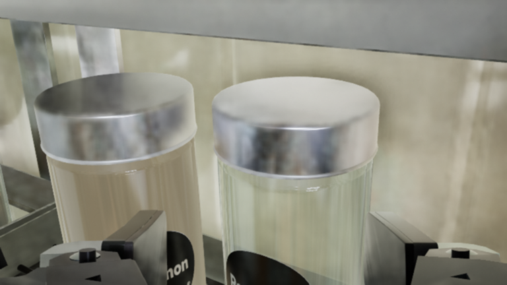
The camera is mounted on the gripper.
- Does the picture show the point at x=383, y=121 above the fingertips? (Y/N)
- Y
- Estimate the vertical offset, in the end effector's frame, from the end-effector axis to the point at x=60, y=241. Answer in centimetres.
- down: 2.6 centimetres
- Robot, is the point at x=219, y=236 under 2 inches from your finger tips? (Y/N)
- N
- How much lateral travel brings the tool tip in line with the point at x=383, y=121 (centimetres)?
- right: 3.7 centimetres
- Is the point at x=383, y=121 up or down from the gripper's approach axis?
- up
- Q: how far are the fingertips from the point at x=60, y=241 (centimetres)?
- ~14.2 centimetres
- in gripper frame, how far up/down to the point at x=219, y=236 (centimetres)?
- down: 1.6 centimetres
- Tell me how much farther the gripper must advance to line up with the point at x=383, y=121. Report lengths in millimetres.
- ~17 millimetres
